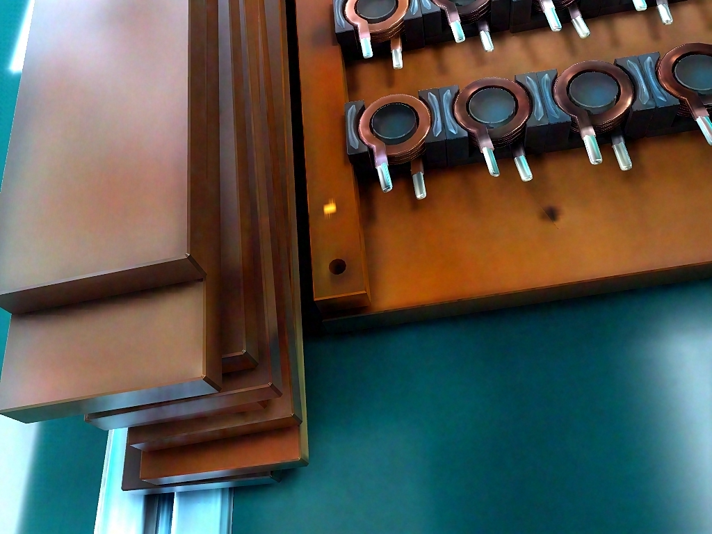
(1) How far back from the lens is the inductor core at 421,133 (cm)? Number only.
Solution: 20.6
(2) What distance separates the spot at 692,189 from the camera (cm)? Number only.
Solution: 19.6
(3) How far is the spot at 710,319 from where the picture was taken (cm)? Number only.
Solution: 18.9
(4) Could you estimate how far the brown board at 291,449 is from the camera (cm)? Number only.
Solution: 17.1
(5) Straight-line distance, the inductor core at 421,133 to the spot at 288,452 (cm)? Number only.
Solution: 10.9
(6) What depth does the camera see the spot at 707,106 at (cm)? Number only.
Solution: 19.4
